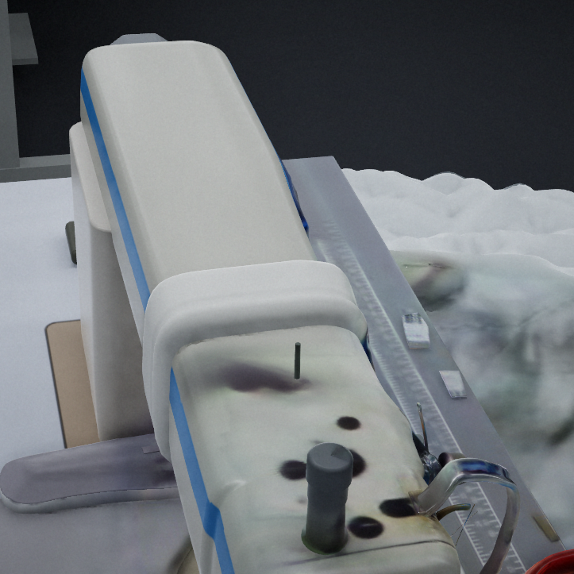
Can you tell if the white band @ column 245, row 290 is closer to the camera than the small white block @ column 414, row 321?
Yes.

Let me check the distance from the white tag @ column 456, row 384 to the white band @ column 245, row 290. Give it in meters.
roughly 0.35 meters

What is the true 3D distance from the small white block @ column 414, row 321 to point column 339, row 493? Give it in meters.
Close to 0.52 meters.

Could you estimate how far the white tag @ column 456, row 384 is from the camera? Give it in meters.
Somewhere near 0.89 meters.

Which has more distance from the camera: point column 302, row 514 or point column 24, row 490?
Point column 24, row 490 is the more distant one.

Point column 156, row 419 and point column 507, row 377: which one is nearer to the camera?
The nearer one is point column 156, row 419.

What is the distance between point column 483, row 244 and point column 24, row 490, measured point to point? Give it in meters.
It's about 0.77 meters.

